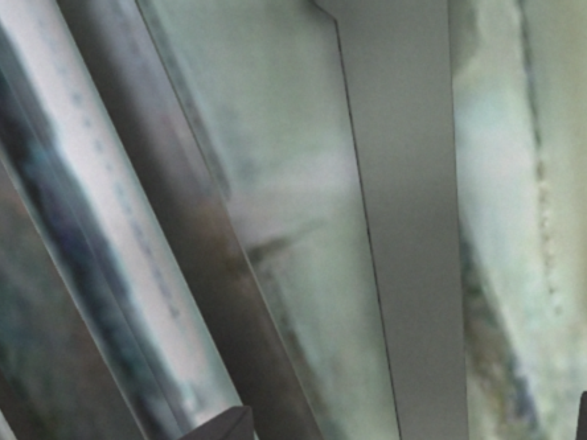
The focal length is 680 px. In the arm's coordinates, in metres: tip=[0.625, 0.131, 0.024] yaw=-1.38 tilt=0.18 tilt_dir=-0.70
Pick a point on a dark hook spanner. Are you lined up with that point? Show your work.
Dark hook spanner: at (407, 127)
Where the gripper would land: (346, 258)
Offset right in the picture ≈ 0.016 m
Offset up in the picture ≈ 0.037 m
Picture right, in the arm's axes = (cos(yaw), sin(yaw)) = (cos(-1.38), sin(-1.38)) = (0.190, -0.982)
Picture up, in the arm's axes = (-sin(yaw), cos(yaw)) = (0.982, 0.190)
Move = offset right * picture right + offset up * picture up = 0.016 * (0.190, -0.982) + 0.037 * (0.982, 0.190) = (0.039, -0.009) m
New position = tip + move = (0.625, 0.131) + (0.039, -0.009) = (0.664, 0.122) m
Length of the move = sqrt(0.039^2 + (-0.009)^2) = 0.040 m
Lined up (within 0.02 m)? 0.040 >= 0.02, so no
